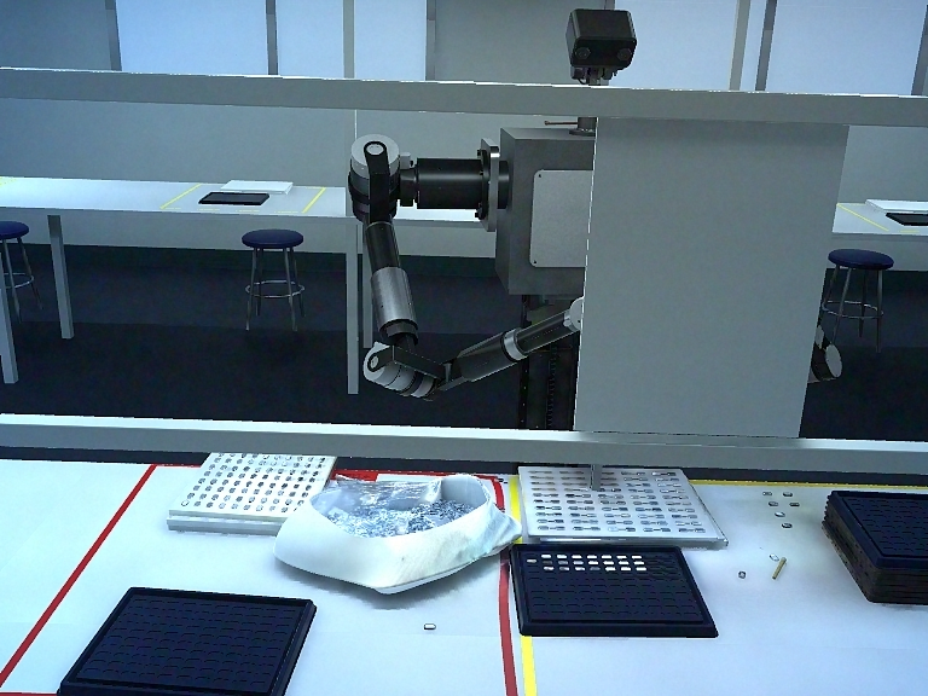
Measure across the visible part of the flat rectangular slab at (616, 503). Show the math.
Physical span ≈ 28.4 cm
Edges: (523, 502), (700, 505)
Span in pixels = √((700 - 523)² + (505 - 502)²) = 177 px
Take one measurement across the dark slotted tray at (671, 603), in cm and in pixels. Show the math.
Physical span ≈ 25.6 cm
Edges: (513, 589), (699, 592)
Span in pixels = √((699 - 513)² + (592 - 589)²) = 186 px
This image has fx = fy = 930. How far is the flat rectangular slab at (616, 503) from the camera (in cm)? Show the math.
Depth = focal length · physical span / span in pixels = 930 · 28.4 / 177 = 149.2 cm
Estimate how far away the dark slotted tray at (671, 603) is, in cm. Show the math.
Depth = focal length · physical span / span in pixels = 930 · 25.6 / 186 = 128.0 cm
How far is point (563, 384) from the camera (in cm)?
208.7
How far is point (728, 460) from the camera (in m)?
0.873
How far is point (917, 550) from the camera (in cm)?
128.9
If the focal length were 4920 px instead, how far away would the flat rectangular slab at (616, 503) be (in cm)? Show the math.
Depth = focal length · physical span / span in pixels = 4920 · 28.4 / 177 = 789.4 cm
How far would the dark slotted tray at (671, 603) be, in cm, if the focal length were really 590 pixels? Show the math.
Depth = focal length · physical span / span in pixels = 590 · 25.6 / 186 = 81.2 cm
